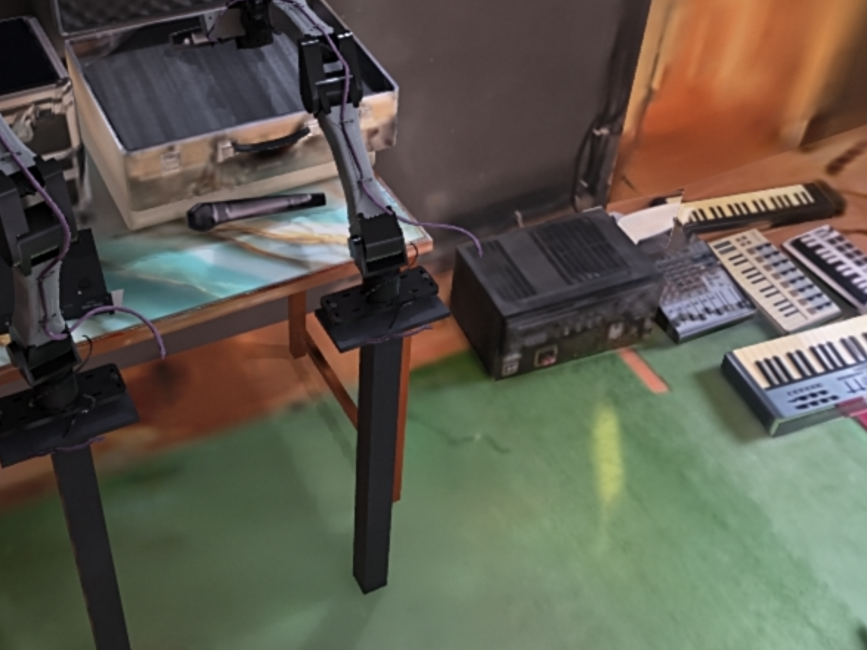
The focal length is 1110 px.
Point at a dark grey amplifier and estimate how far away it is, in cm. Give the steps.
Pixel: (575, 296)
Edges: (453, 317), (657, 266)
Size in the image = √((657 - 453)² + (317 - 266)²) = 210 px
Real size ≈ 54.7 cm
Distance = focal length × real size / size in the image = 1110 × 54.7 / 210 = 289.1 cm
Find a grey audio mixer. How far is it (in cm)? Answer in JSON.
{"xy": [696, 310], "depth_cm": 300.2}
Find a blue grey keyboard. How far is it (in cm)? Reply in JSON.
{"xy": [804, 364], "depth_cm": 285.6}
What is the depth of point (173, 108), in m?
2.046
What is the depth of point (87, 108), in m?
2.064
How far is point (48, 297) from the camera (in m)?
1.512
